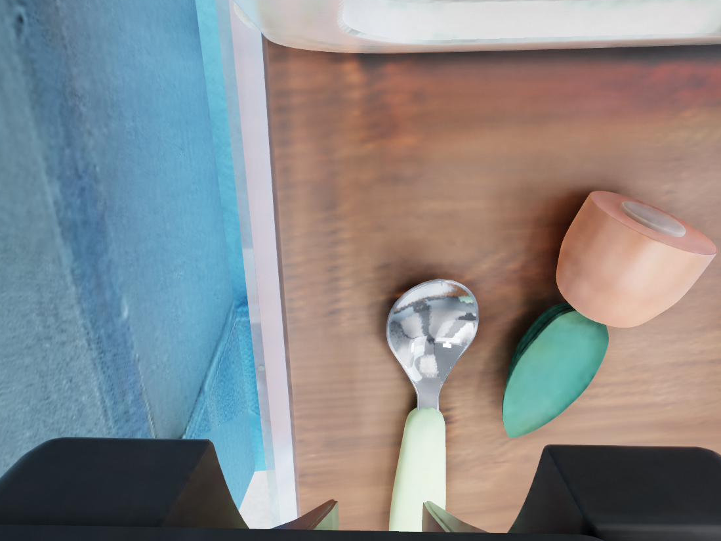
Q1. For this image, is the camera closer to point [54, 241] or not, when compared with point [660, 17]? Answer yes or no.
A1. no

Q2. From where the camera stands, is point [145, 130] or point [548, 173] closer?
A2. point [548, 173]

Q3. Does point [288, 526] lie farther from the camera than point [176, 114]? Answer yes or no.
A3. no

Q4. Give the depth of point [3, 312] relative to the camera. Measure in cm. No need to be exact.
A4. 18

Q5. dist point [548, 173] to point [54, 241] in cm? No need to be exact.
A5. 21

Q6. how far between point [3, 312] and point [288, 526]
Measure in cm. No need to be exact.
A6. 16

